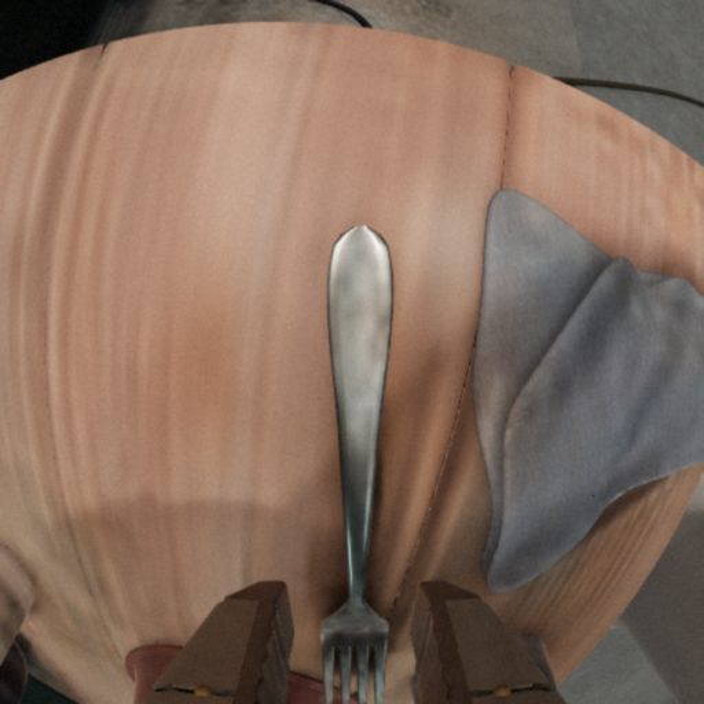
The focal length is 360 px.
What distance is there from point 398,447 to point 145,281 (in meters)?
0.092

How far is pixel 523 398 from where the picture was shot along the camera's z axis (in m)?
0.095

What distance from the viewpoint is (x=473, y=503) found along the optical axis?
0.360 feet

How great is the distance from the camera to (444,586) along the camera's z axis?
0.073m

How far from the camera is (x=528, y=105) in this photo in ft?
0.281

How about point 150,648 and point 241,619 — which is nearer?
point 241,619

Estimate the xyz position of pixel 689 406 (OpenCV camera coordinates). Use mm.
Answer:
(128, 21, 94)

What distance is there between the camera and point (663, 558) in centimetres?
25.5

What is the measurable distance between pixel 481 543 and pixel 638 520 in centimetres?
8.2

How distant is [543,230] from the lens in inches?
3.55

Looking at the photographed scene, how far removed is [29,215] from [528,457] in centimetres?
19.4

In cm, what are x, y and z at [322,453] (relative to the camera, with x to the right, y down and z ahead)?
(-0.9, 3.0, 10.6)

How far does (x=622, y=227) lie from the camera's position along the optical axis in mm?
92

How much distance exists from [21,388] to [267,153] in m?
0.132

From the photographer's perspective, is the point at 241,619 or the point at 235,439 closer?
the point at 241,619

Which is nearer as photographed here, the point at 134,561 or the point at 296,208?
the point at 296,208

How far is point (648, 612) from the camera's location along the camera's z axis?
0.753 feet

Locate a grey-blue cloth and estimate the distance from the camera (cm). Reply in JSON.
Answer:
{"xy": [543, 367], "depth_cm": 9.2}

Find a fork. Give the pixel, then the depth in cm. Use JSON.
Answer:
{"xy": [359, 246], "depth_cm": 9.2}
